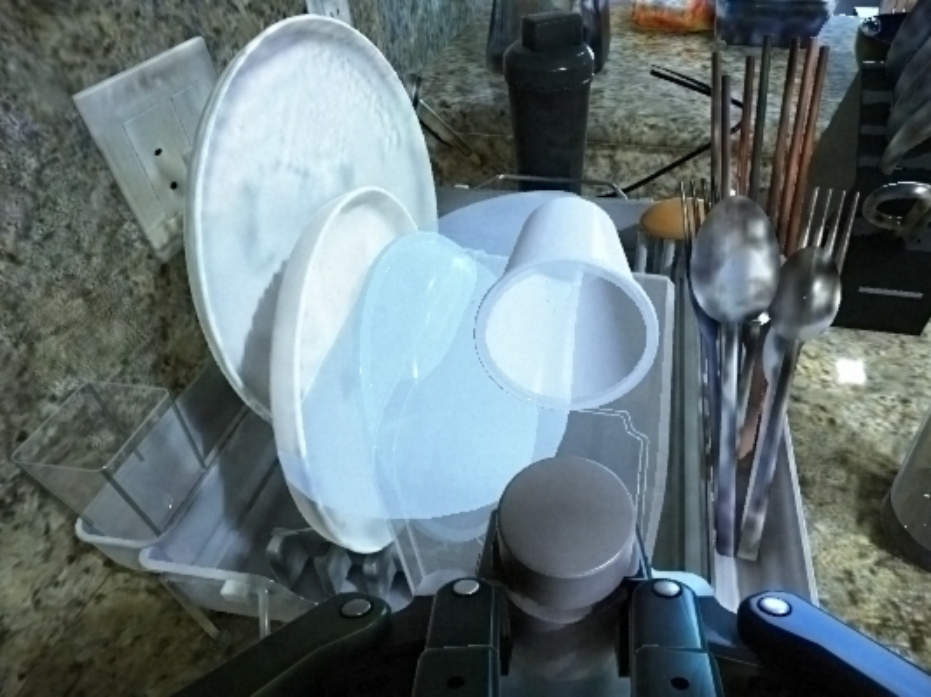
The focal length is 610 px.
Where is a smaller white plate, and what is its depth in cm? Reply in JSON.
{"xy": [320, 304], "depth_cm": 29.2}
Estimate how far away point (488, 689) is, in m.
0.08
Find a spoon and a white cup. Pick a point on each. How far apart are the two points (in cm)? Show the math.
Spoon: at (734, 285), depth ≈ 30.2 cm
White cup: at (540, 343), depth ≈ 29.9 cm
Offset across the image ≈ 10.1 cm
Depth offset = 30.2 - 29.9 = 0.3 cm
Total distance = sqrt(offset across the image^2 + depth offset^2) = sqrt(10.1^2 + 0.3^2) = 10.1 cm
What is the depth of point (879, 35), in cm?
78.4
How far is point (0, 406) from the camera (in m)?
0.33
